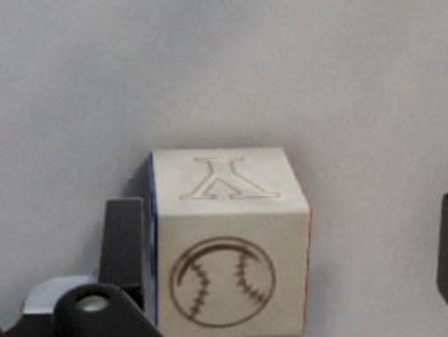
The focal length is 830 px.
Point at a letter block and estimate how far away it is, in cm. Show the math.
Pixel: (246, 200)
Edge pixels: (149, 244), (309, 244)
Apparent size = 309 - 149 = 160 px
True size ≈ 3.2 cm
Depth = focal length * true size / apparent size = 830 * 3.2 / 160 = 16.6 cm
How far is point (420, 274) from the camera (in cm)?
20.3
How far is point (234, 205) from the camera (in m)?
0.163
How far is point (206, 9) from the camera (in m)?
0.180
